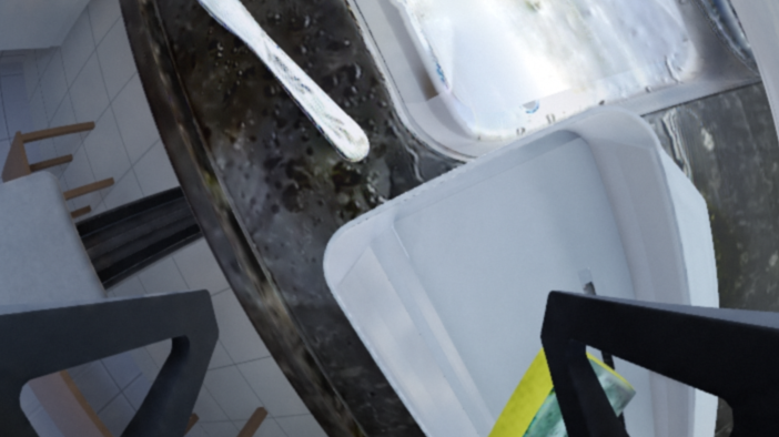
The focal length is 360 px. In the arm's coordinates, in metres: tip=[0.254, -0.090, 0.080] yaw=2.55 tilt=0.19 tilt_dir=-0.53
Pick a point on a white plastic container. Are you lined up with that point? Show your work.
White plastic container: pixel (350, 246)
Going straight down, the gripper lands at: (429, 210)
Offset right in the image ≈ -0.029 m
Offset up in the image ≈ -0.006 m
Image right, in the arm's axes = (cos(yaw), sin(yaw)) = (cos(2.55), sin(2.55)) = (-0.830, 0.558)
Image up, in the arm's axes = (-sin(yaw), cos(yaw)) = (-0.558, -0.830)
Move = offset right · image right + offset up · image up = -0.029 · (-0.830, 0.558) + (-0.006) · (-0.558, -0.830) = (0.027, -0.011) m
Target = tip + move = (0.254, -0.090) + (0.027, -0.011) = (0.281, -0.101) m
Length of the move = √(0.027² + (-0.011)²) = 0.029 m
Lined up (within 0.02 m)? 0.029 ≥ 0.02, so no
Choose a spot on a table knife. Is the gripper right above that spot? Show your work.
Table knife: pixel (244, 28)
Going straight down, the gripper lands at: (429, 210)
Offset right in the image ≈ -0.111 m
Offset up in the image ≈ 0.112 m
Image right, in the arm's axes = (cos(yaw), sin(yaw)) = (cos(2.55), sin(2.55)) = (-0.830, 0.558)
Image up, in the arm's axes = (-sin(yaw), cos(yaw)) = (-0.558, -0.830)
Move = offset right · image right + offset up · image up = -0.111 · (-0.830, 0.558) + 0.112 · (-0.558, -0.830) = (0.030, -0.155) m
Target = tip + move = (0.254, -0.090) + (0.030, -0.155) = (0.284, -0.245) m
Length of the move = √(0.030² + (-0.155)²) = 0.158 m
Lined up (within 0.02 m)? 0.158 ≥ 0.02, so no
